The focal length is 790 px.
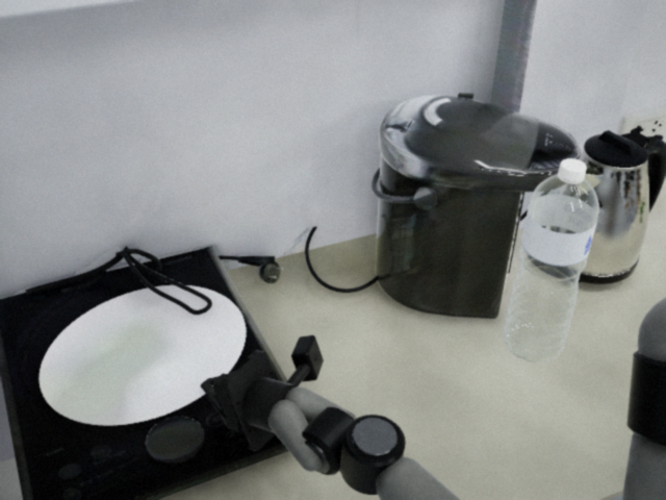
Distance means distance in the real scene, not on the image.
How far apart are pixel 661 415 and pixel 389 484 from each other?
11.34 inches

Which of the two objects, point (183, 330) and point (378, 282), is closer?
point (183, 330)

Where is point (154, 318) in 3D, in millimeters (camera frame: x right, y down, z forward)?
(-253, 97, 1117)

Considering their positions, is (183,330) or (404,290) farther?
(404,290)

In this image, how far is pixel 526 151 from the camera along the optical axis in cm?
106.5

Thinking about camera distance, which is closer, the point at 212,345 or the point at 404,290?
the point at 212,345

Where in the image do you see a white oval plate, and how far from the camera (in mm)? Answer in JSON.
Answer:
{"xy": [143, 363], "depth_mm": 1038}

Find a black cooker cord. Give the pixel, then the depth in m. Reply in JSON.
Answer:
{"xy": [31, 291], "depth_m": 1.166}

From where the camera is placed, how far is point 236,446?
3.137 feet

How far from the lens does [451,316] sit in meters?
1.217

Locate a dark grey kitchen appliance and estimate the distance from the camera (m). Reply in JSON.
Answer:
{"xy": [465, 201], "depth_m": 1.083}

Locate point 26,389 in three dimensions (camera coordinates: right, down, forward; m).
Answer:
(-0.400, 0.181, 1.026)

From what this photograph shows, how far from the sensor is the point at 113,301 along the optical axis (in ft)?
3.774

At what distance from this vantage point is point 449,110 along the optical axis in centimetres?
111.0

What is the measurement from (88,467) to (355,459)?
1.140 ft

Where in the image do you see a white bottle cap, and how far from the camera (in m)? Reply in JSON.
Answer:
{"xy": [575, 172], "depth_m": 0.968}

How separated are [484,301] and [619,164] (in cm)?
28.3

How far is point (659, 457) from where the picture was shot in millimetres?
590

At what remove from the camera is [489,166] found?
1050 mm

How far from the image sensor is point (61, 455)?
3.097 feet

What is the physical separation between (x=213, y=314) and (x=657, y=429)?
66.1cm

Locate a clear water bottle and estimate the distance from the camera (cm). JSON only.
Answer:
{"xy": [570, 234], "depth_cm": 99.2}
